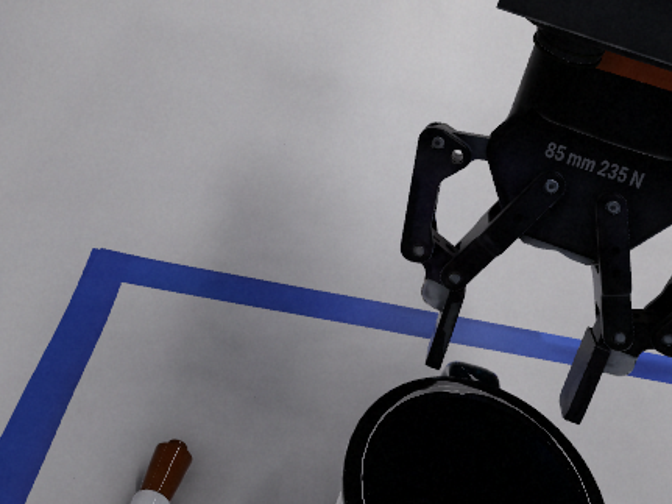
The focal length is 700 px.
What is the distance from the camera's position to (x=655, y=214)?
0.927 ft

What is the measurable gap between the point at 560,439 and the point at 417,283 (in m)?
0.20

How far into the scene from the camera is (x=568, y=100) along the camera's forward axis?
25.8cm

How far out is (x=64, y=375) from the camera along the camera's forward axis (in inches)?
15.36

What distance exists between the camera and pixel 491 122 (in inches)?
26.51

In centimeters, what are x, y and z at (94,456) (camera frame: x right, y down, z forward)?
(-11.5, 9.4, 36.3)

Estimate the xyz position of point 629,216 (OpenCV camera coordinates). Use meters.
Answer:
(0.121, -0.016, 0.285)

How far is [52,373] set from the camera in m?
0.39

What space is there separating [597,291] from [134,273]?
0.28 metres

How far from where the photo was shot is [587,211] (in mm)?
288

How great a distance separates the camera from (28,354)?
15.53 inches

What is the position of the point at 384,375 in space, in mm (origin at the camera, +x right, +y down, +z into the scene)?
(30, 69, 430)

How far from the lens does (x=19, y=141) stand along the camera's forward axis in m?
0.52

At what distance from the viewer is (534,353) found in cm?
46.5
